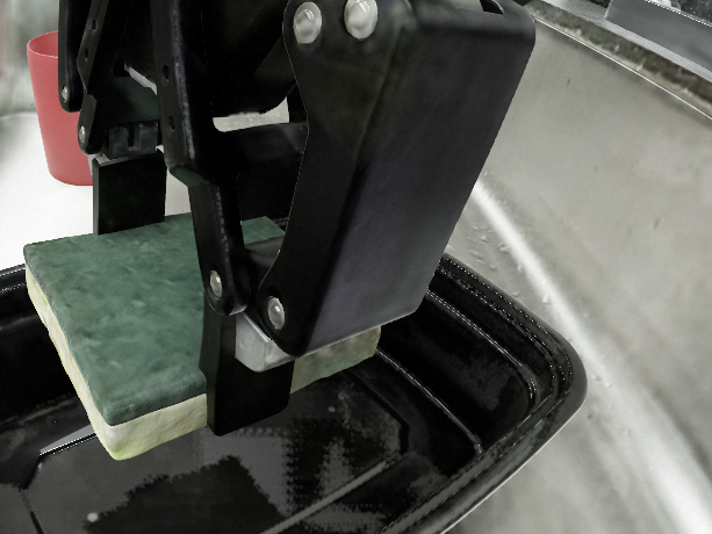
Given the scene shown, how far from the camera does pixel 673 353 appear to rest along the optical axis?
0.221 metres

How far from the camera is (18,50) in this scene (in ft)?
1.367

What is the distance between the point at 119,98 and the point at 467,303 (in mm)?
152

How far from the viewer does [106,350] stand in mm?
126

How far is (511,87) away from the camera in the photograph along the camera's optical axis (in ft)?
0.269

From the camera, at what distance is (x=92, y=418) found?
0.404 feet

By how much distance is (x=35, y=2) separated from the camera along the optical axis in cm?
39.9

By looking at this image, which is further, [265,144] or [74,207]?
[74,207]

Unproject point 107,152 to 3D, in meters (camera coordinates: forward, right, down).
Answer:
(0.157, -0.069, -0.032)

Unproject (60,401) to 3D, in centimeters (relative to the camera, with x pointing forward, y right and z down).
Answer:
(20.3, -11.0, 4.9)

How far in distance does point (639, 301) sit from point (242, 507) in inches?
7.21

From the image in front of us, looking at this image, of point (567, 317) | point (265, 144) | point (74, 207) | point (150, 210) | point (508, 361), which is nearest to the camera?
point (265, 144)

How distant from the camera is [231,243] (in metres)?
0.104

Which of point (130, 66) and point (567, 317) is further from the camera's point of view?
point (567, 317)

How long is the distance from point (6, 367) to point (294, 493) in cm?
10.9

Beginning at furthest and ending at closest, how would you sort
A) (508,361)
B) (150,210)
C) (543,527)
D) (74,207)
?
1. (74,207)
2. (508,361)
3. (543,527)
4. (150,210)

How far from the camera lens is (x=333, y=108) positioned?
2.92 inches

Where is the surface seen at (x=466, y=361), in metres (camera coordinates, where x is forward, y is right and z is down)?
(0.234, 0.043, 0.037)

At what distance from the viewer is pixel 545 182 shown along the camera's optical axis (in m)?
0.330

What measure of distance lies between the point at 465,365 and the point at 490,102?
0.167 metres

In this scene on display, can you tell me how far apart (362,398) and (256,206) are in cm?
13.7

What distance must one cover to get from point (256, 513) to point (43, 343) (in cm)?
9.5

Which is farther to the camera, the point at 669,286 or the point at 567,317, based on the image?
the point at 567,317
